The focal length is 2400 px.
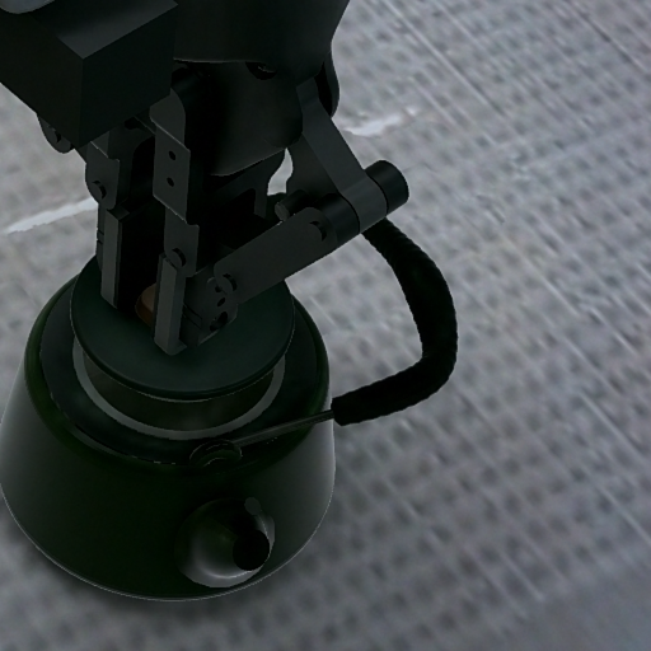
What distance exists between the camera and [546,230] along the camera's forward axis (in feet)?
2.622

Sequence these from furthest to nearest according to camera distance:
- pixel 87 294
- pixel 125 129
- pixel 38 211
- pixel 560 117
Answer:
1. pixel 560 117
2. pixel 38 211
3. pixel 87 294
4. pixel 125 129

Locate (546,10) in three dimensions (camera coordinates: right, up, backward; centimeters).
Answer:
(8.0, 11.4, -87.1)

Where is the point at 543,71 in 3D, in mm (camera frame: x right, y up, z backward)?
(77, 90, -850)

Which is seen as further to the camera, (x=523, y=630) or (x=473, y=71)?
(x=473, y=71)

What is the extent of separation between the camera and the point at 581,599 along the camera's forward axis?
0.704m

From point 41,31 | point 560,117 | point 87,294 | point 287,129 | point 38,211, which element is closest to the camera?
point 41,31

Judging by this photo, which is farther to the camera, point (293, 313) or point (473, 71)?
point (473, 71)

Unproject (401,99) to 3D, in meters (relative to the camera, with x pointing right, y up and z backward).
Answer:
(0.026, 0.078, -0.831)

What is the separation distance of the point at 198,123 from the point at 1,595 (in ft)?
0.592

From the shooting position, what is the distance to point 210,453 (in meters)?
0.645

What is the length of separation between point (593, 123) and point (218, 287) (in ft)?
0.822

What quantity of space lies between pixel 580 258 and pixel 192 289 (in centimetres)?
20.9

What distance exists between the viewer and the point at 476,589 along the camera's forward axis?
0.702m

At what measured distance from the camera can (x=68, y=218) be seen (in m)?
0.776

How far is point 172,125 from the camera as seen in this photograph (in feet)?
1.850

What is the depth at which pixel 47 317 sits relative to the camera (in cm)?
67.5

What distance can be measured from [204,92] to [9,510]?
0.188 metres

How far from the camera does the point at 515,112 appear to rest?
83.4cm

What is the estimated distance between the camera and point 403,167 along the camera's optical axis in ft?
2.659

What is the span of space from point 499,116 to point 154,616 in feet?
0.793

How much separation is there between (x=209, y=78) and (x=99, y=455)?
0.133 metres

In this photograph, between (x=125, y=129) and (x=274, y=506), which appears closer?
(x=125, y=129)
